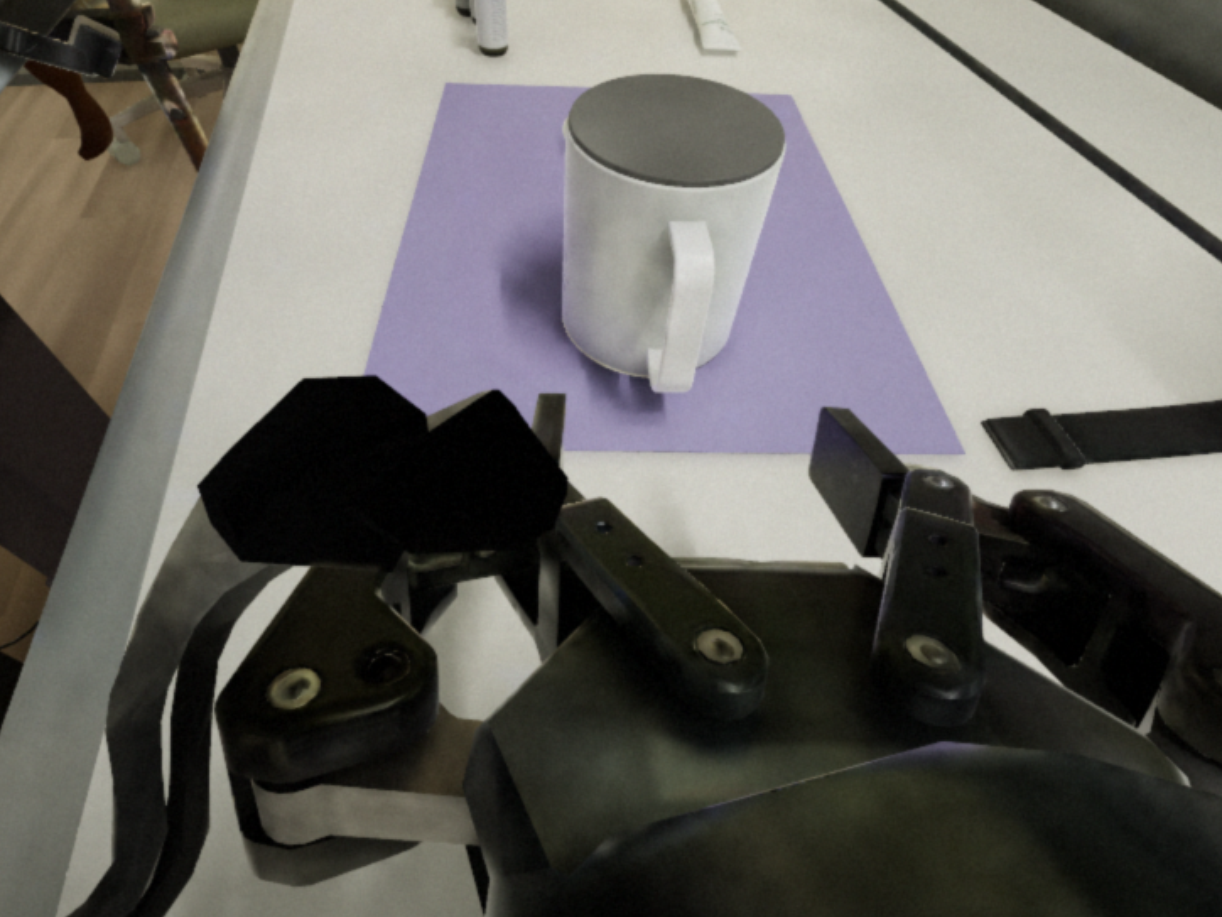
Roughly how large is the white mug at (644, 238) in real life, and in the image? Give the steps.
Physical size ≈ 12.5 cm
Endpoints: (605, 366), (694, 77)
Size in the image = √((694 - 605)² + (366 - 77)²) = 302 px
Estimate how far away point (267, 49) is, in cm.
49.4
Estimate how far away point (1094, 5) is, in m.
0.623
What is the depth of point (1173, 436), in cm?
28.1
